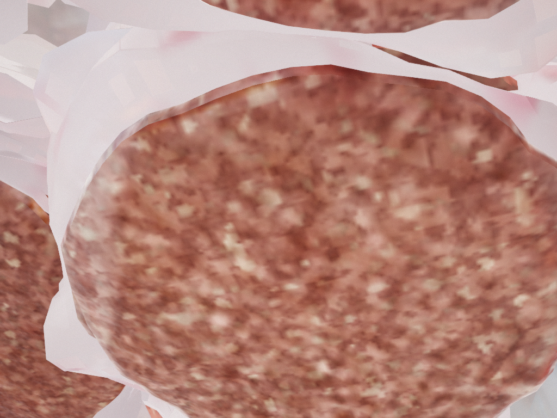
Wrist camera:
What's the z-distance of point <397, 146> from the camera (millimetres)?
107 millimeters
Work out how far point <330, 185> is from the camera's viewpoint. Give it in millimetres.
113 millimeters
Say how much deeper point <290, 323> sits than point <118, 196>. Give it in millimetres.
21 millimeters
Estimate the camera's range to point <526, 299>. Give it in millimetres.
131 millimeters
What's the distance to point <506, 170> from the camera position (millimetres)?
108 millimeters
